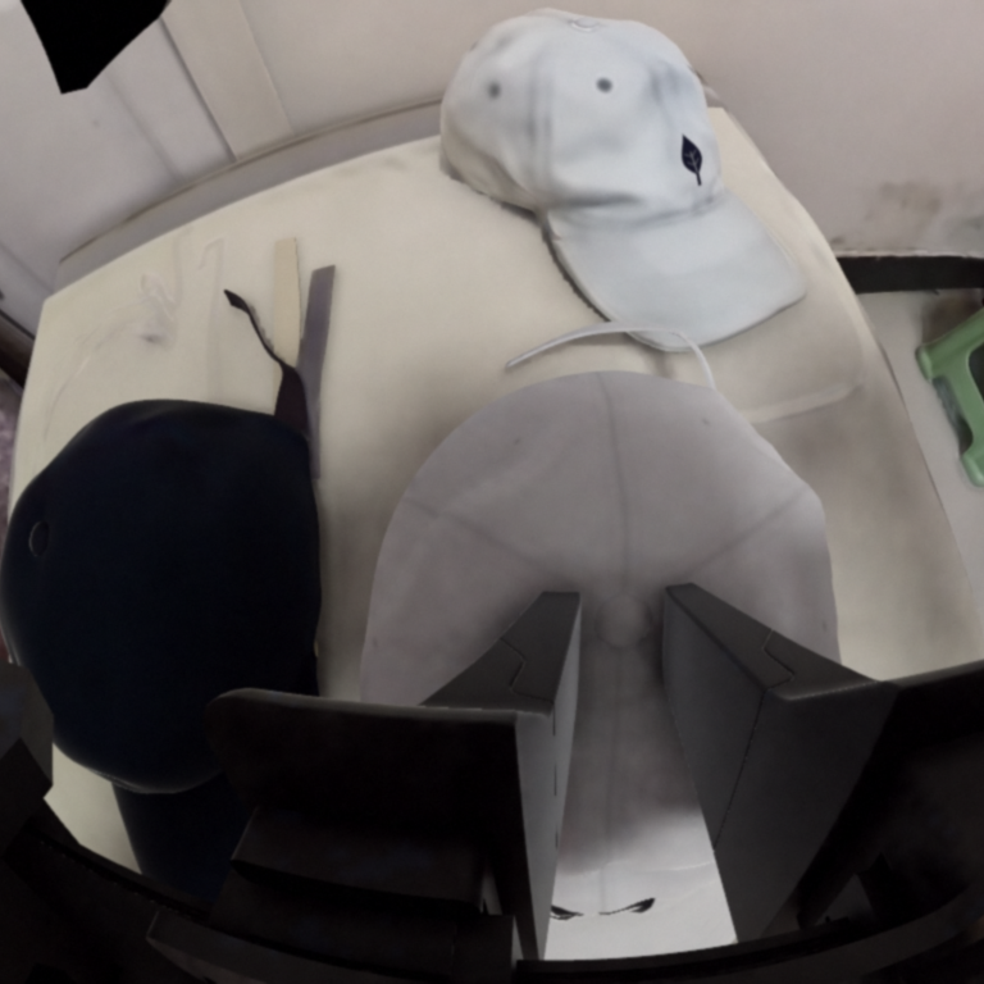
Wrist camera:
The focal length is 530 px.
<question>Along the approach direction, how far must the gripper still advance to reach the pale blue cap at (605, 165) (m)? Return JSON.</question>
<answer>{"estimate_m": 0.19}</answer>
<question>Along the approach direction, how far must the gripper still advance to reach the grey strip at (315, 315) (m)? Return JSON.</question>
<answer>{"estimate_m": 0.22}</answer>
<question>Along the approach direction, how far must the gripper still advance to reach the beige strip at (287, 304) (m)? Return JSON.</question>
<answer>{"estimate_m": 0.23}</answer>
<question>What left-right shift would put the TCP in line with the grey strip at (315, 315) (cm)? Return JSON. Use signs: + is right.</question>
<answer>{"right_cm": -17}</answer>
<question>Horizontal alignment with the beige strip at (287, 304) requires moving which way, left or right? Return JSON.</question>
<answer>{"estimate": "left"}</answer>
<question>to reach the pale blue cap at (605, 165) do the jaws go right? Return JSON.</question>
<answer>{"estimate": true}</answer>
